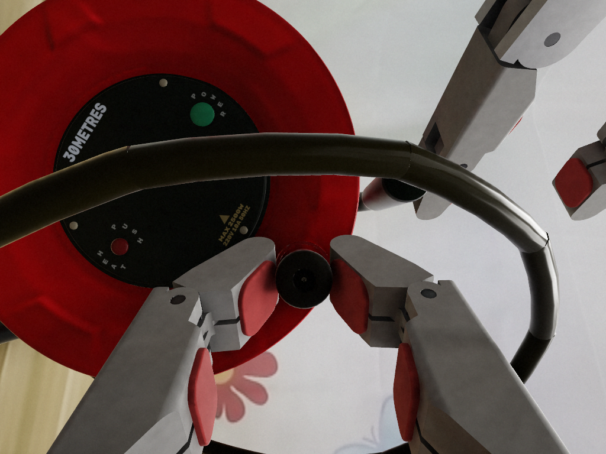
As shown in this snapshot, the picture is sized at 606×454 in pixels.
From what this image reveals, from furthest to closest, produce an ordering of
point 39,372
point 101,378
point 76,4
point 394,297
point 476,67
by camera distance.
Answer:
point 39,372 > point 76,4 > point 476,67 > point 394,297 > point 101,378

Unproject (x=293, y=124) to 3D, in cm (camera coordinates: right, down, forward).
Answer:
(-0.6, -6.1, 20.9)

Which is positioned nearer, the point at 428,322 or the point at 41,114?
the point at 428,322

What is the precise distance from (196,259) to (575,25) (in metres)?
0.214

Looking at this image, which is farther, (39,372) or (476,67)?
(39,372)

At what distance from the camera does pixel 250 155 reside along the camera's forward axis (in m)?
0.052

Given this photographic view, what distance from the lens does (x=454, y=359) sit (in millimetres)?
107

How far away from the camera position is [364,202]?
0.304 meters

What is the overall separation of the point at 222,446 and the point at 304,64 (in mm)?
210

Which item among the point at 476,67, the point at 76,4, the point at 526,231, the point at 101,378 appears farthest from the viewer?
the point at 76,4

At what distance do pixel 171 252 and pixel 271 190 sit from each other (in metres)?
0.071

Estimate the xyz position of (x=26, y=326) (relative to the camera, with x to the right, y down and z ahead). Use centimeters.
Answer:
(-15.8, 5.7, 20.0)

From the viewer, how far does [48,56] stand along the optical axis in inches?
8.03

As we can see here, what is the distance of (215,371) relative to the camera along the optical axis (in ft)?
0.663

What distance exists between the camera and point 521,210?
73 mm

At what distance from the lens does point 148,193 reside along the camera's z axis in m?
0.213

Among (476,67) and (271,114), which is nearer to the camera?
(476,67)

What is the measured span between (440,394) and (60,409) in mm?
406

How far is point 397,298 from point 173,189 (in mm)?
147

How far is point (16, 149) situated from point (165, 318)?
0.164 meters

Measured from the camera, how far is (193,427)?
111 millimetres

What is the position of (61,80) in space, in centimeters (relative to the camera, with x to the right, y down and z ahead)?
(-14.4, -8.8, 20.9)

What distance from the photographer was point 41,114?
209mm
